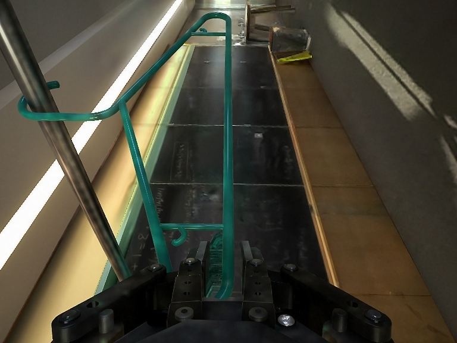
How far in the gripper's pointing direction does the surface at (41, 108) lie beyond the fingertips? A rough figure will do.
11 cm
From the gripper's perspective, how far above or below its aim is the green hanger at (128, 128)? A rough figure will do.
9 cm up
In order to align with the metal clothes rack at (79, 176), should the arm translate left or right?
Left
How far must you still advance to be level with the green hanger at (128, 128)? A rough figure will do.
8 cm
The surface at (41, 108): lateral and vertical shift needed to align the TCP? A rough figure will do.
20 cm left; 12 cm up
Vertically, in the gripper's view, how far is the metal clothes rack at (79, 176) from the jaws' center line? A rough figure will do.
4 cm up
